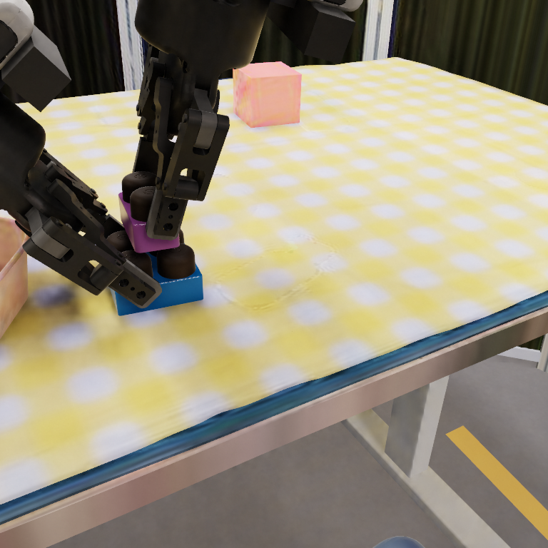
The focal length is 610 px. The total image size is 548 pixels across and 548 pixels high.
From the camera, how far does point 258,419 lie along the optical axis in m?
0.362

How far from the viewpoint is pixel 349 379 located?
39.4cm

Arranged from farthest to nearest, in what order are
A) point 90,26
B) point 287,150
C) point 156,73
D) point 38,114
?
point 90,26 → point 38,114 → point 287,150 → point 156,73

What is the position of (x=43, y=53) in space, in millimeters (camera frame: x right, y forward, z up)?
(-125, 330, 119)

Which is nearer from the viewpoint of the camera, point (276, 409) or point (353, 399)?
point (276, 409)

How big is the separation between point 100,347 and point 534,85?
3.725 ft

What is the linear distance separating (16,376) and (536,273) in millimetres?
406

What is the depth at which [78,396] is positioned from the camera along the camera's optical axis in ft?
1.221

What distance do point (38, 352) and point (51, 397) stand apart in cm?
4.6

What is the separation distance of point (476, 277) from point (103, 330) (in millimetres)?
297

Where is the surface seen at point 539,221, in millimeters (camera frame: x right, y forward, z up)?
(257, 592, 51)

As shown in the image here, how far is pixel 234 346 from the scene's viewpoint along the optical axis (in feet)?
1.369

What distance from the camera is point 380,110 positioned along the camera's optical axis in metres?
0.882

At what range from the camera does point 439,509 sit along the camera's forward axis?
115.4cm

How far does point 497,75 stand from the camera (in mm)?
1248

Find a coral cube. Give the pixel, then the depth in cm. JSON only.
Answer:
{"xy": [253, 91], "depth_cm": 77.9}

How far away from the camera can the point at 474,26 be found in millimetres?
1211
